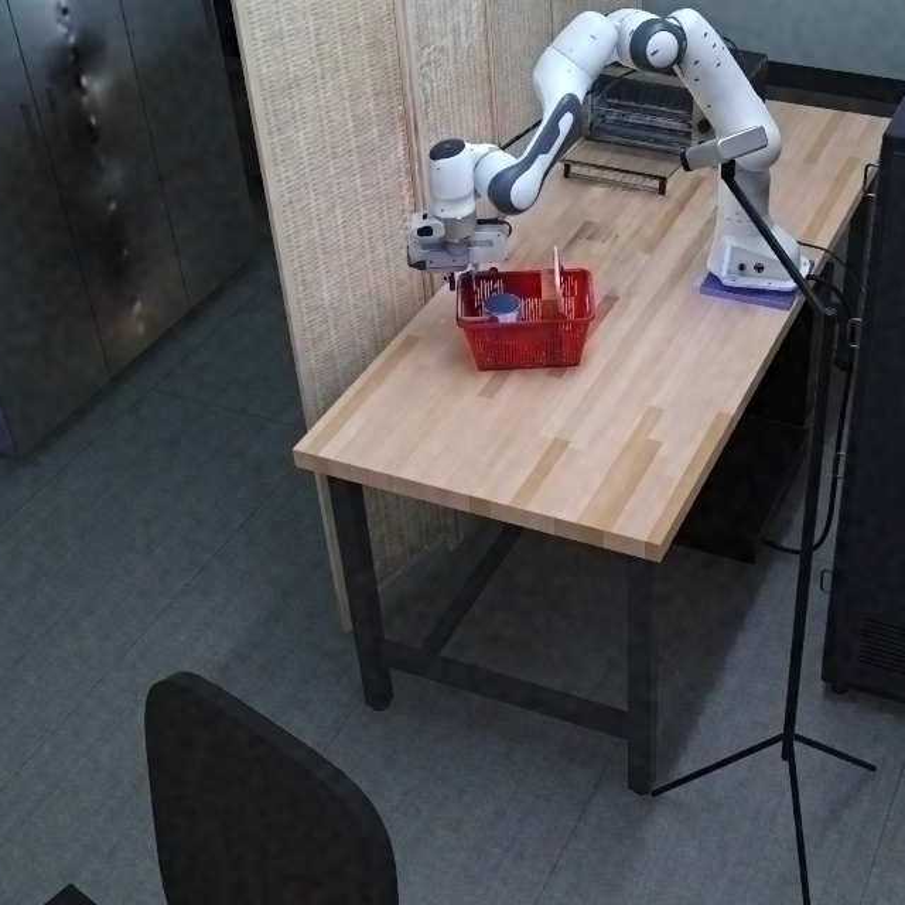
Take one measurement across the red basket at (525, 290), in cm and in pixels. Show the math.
Real span ≈ 28.1 cm
Opposite edges: (456, 312), (595, 305)
Apparent span = √((595 − 456)² + (312 − 305)²) = 139 px
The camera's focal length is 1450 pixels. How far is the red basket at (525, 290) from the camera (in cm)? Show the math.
Depth = focal length × real span / apparent span = 1450 × 28.1 / 139 = 293.1 cm
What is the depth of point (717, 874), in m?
2.946
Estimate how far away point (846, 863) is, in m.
2.961
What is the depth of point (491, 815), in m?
3.074
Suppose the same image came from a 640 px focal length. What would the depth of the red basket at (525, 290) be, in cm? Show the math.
Depth = focal length × real span / apparent span = 640 × 28.1 / 139 = 129.4 cm
